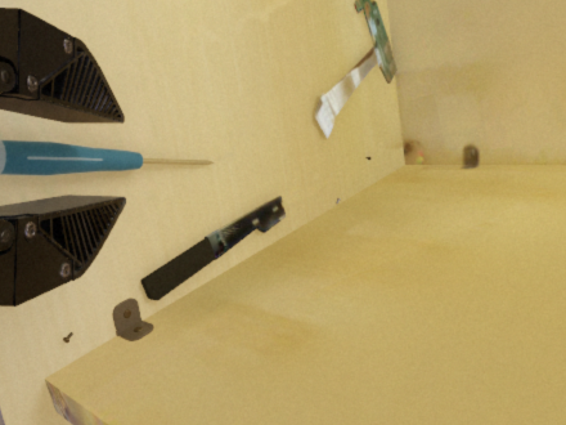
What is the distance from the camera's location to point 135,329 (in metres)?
0.24

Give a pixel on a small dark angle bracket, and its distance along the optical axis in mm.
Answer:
[127,311], 239 mm

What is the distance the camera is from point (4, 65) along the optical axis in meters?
0.11

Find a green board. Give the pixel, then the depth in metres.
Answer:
[377,56], 0.443 metres

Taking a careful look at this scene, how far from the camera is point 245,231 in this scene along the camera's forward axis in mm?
304

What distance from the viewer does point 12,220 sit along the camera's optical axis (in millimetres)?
119

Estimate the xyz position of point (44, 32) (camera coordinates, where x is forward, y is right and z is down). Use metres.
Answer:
(0.125, -0.072, -0.054)

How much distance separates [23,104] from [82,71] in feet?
0.08

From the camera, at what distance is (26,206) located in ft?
0.49

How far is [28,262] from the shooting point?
0.415ft

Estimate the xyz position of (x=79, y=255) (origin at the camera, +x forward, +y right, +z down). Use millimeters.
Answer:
(156, -72, 14)

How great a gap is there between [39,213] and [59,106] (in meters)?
0.03

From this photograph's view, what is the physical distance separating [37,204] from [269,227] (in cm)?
18.5

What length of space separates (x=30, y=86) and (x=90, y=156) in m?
0.09

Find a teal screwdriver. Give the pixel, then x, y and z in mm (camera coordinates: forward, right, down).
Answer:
[35,161], at (181, -104, -22)

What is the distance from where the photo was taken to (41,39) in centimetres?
12.4

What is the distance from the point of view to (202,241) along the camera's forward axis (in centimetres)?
27.6
